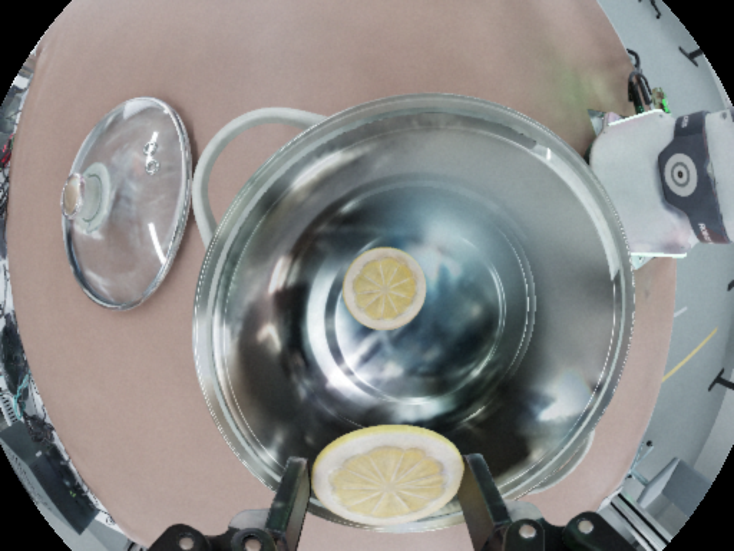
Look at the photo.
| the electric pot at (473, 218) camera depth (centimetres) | 19 |
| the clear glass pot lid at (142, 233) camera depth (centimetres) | 19 |
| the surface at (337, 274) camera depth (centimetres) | 19 |
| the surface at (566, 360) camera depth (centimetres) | 16 |
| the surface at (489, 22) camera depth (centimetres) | 21 |
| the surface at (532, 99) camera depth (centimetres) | 22 |
